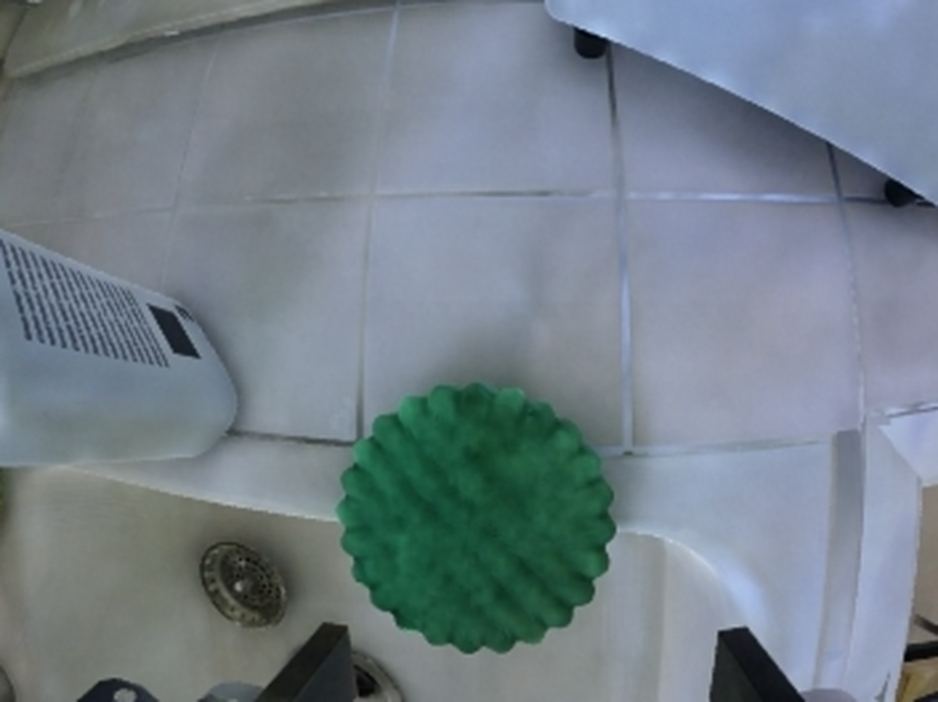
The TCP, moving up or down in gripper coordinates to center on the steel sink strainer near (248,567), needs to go 117 mm down.
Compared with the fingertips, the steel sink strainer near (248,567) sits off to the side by 246 mm to the left.
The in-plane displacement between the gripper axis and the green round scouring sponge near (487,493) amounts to 15 mm to the left and 30 mm up.
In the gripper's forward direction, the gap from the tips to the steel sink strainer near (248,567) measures 263 mm.
